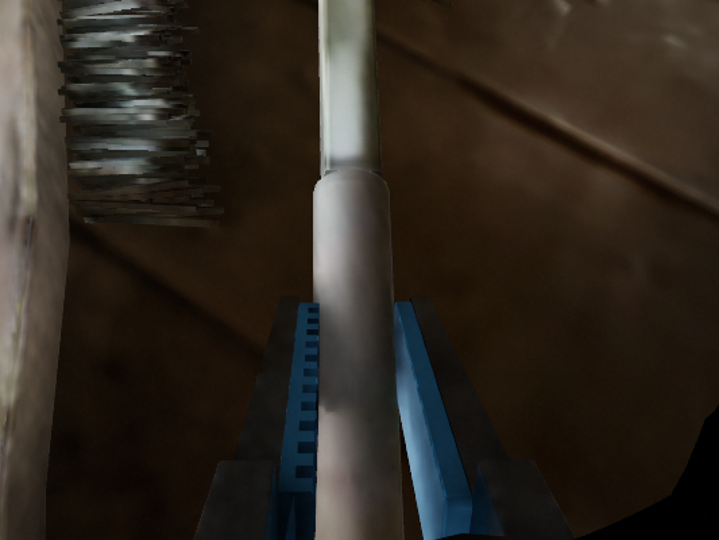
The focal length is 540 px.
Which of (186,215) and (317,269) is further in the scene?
(186,215)

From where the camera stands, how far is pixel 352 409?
96 millimetres

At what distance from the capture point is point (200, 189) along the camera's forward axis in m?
0.141

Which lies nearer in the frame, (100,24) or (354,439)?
(354,439)

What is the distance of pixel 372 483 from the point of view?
0.307 feet

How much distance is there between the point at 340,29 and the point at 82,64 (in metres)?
0.082

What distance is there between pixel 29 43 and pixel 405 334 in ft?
0.456

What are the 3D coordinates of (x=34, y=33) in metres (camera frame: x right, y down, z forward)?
(-0.096, -0.070, 0.153)

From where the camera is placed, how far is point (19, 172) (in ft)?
0.452

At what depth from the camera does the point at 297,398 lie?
2.98 inches

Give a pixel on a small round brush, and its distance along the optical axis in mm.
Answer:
(359, 462), 94 mm

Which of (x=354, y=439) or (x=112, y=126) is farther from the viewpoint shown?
(x=112, y=126)

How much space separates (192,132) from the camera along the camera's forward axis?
158 millimetres

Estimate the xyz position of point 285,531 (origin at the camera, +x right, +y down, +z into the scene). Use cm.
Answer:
(-0.8, 2.9, 6.1)

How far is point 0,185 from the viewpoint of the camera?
13.7cm

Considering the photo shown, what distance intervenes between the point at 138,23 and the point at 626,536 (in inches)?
7.00

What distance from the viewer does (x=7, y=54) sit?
146 millimetres

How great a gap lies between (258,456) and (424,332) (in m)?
0.038
